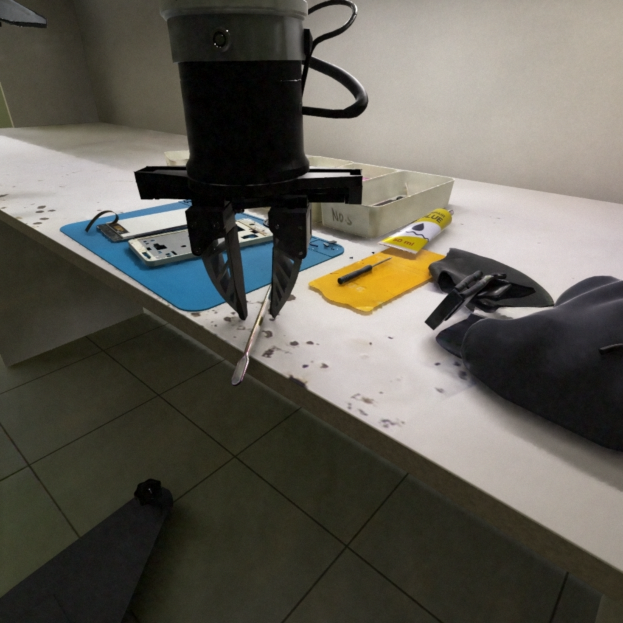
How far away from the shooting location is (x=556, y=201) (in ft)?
2.142

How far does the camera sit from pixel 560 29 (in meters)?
0.614

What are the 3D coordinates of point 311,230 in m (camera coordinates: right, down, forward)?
(0.000, -0.058, 0.305)

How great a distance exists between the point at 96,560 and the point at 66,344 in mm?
1070

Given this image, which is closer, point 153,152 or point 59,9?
point 153,152

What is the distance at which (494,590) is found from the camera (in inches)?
36.49

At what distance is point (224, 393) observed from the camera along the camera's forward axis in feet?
4.881

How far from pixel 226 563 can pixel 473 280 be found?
3.125 ft

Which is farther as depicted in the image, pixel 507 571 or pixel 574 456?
pixel 507 571

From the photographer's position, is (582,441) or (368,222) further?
(368,222)

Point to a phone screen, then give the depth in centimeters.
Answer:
[164,221], 52.5 centimeters

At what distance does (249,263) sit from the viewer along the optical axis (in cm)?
42.4

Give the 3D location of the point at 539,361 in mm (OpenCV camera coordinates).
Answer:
(125, 27, 233)

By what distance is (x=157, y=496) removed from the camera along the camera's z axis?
3.333 ft

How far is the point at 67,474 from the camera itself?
118.3cm

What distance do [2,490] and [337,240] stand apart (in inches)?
47.74

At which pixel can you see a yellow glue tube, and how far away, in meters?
(417, 238), 0.455 meters

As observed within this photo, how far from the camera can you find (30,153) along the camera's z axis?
3.233 ft

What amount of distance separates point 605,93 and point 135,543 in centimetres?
122.2
